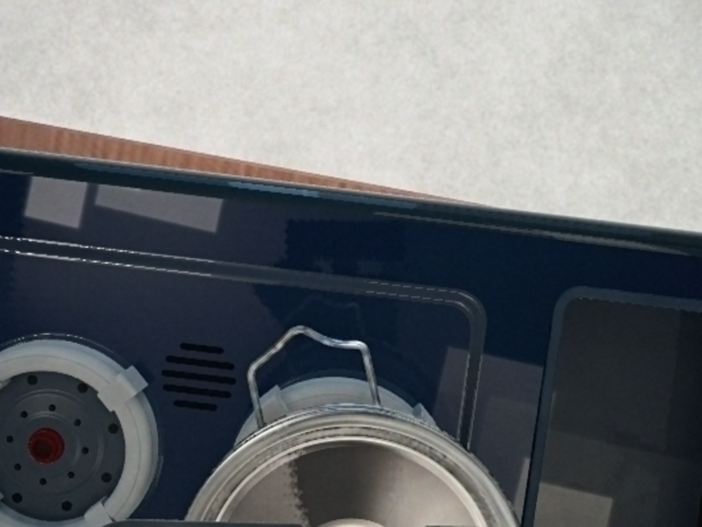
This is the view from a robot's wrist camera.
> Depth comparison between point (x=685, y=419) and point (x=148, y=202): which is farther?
point (x=685, y=419)
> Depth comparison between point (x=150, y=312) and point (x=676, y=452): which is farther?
point (x=676, y=452)
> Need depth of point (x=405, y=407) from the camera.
approximately 19.1 centimeters
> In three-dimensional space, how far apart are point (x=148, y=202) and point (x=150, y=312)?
approximately 4.2 centimeters
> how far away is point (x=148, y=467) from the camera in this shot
approximately 19.0 centimeters
